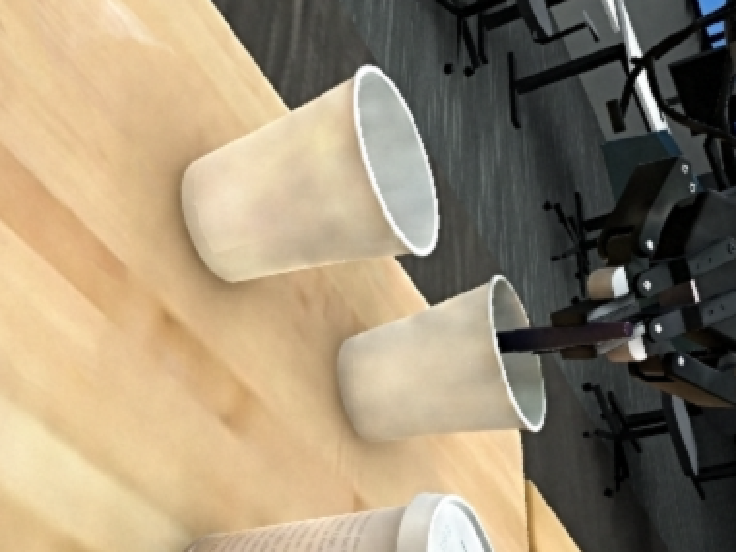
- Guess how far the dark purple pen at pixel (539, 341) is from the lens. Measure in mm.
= 457
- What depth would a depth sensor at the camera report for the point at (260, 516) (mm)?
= 401
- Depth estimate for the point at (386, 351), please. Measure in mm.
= 491
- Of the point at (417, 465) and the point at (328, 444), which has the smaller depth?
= point at (328, 444)
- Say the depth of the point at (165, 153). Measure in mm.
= 407
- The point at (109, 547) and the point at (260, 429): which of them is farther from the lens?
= point at (260, 429)
